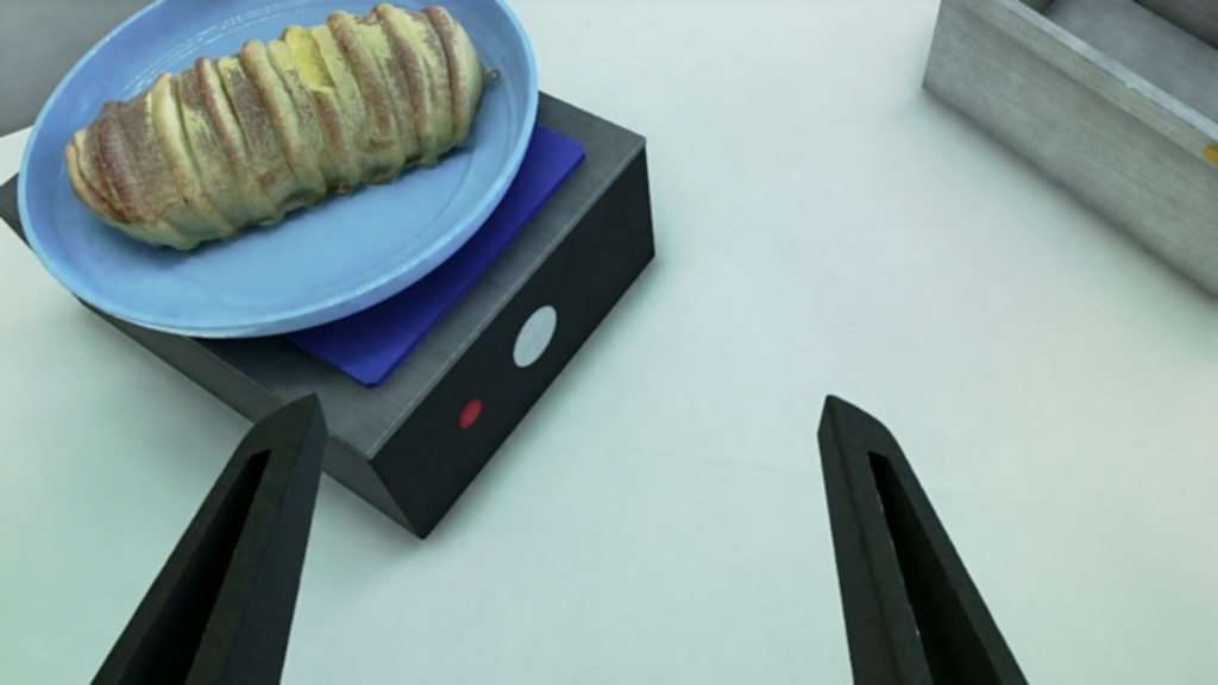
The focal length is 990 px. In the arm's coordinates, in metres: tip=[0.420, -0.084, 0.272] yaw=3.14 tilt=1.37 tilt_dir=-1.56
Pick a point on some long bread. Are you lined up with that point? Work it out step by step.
Long bread: at (336, 119)
Where the gripper would land if lowered straight down: below the image
Gap right in the image ≈ -0.104 m
Gap up in the image ≈ 0.197 m
Image right, in the arm's axes = (cos(yaw), sin(yaw)) = (cos(3.14), sin(3.14)) = (-1.000, 0.002)
Image up, in the arm's axes = (-sin(yaw), cos(yaw)) = (-0.002, -1.000)
Move = gap right * image right + gap up * image up = -0.104 * (-1.000, 0.002) + 0.197 * (-0.002, -1.000) = (0.104, -0.197) m
New position = tip + move = (0.420, -0.084) + (0.104, -0.197) = (0.524, -0.281) m
Length of the move = sqrt(0.104^2 + (-0.197)^2) = 0.223 m
Lined up (within 0.02 m)? 0.223 >= 0.02, so no
